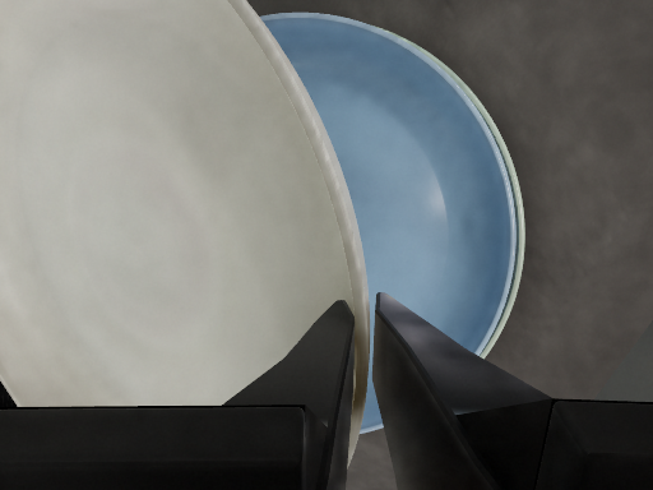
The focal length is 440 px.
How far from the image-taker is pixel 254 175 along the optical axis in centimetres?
11.7

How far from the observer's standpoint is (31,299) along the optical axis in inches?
7.81

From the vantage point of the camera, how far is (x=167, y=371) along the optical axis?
0.165 meters

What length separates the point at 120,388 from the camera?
0.617ft

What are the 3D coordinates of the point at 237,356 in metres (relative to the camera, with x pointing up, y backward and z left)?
(-0.036, -0.142, 0.028)

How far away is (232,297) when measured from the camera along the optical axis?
13.5 cm

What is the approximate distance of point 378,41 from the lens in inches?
7.27

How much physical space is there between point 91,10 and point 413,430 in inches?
5.61

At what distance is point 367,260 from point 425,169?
0.052 meters

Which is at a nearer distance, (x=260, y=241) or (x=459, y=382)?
(x=459, y=382)

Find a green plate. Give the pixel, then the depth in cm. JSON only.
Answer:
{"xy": [503, 317], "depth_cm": 18.8}

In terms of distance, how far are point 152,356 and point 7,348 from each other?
0.258 feet

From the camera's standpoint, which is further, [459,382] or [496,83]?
[496,83]

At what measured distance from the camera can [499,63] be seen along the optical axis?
19.7 centimetres

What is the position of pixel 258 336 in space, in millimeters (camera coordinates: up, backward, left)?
(-28, -135, 21)

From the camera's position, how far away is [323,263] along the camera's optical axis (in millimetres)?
114

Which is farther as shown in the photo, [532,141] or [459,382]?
[532,141]

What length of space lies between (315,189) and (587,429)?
85mm
